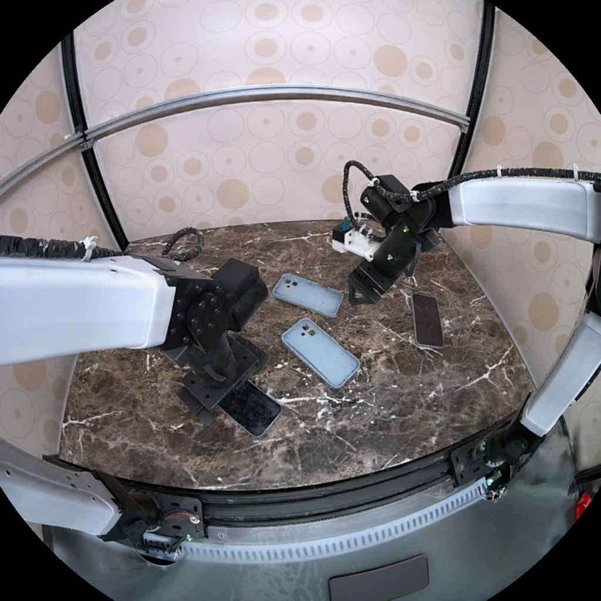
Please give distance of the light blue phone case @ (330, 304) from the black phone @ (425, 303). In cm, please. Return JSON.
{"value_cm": 23.4}
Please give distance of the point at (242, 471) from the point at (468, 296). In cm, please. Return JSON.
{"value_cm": 67.7}
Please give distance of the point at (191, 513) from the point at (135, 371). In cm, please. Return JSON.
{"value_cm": 29.7}
